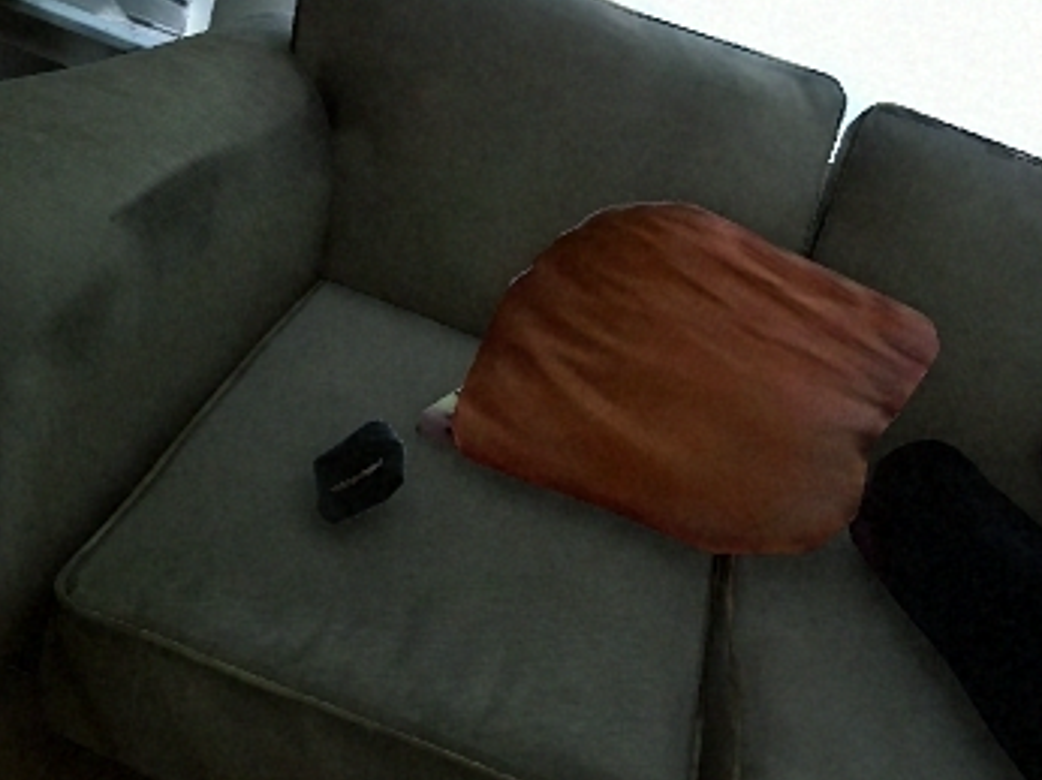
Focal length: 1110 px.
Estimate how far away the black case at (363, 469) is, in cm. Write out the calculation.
True span ≈ 8.9 cm
Opposite edges: (316, 501), (403, 443)
Span in the image = √((403 − 316)² + (501 − 443)²) = 105 px
Distance = focal length × true span ÷ span in the image = 1110 × 8.9 ÷ 105 = 94.1 cm
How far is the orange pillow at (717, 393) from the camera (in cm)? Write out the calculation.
True span ≈ 41.4 cm
Opposite edges: (503, 296), (867, 462)
Span in the image = √((867 − 503)² + (462 − 296)²) = 400 px
Distance = focal length × true span ÷ span in the image = 1110 × 41.4 ÷ 400 = 114.9 cm
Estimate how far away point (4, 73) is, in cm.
184.5
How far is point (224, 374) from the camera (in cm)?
114.9
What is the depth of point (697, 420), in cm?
110.8
